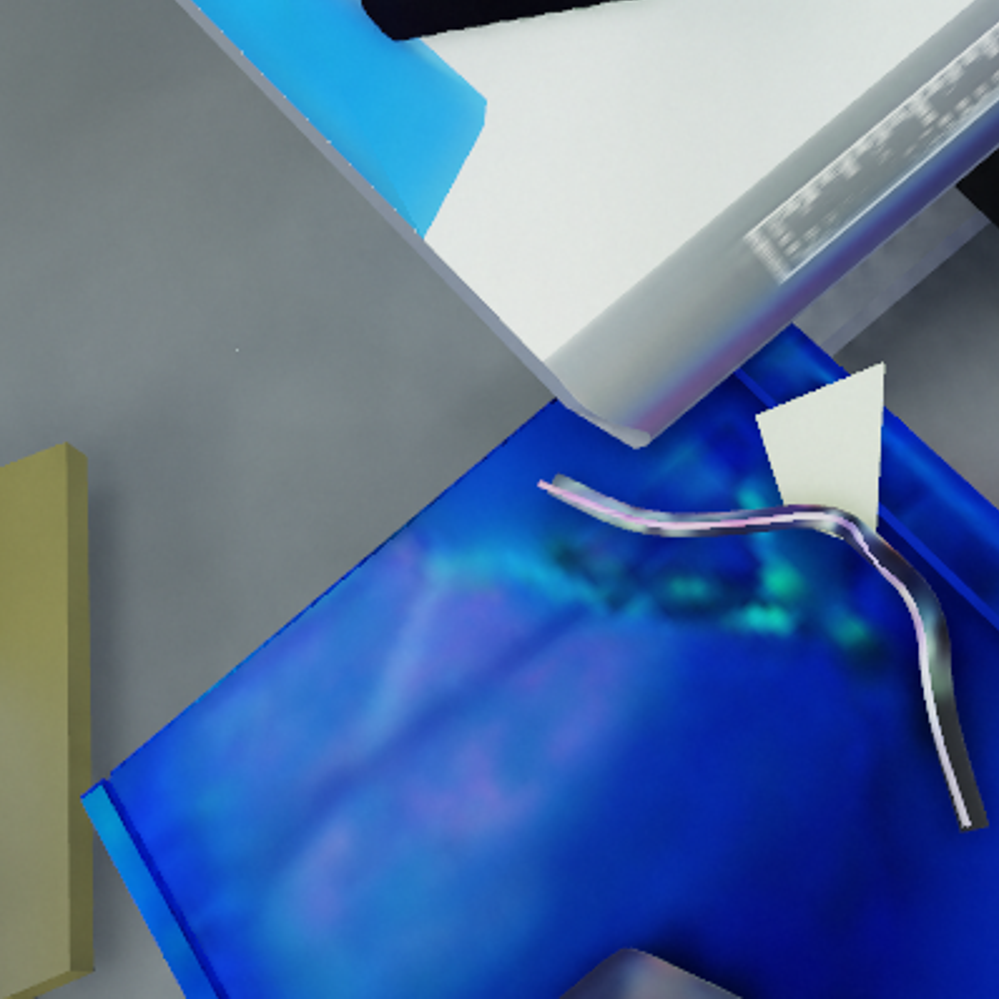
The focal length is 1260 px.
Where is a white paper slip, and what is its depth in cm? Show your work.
Pixel: (839, 427)
Endpoints: (763, 442), (880, 448)
Size in pixels = sqrt((880 - 763)**2 + (448 - 442)**2) = 117 px
True size ~ 4.6 cm
Distance = focal length * true size / size in pixels = 1260 * 4.6 / 117 = 49.5 cm
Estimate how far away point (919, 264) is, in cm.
119.2
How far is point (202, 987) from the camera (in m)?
0.50
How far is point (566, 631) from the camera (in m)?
0.51
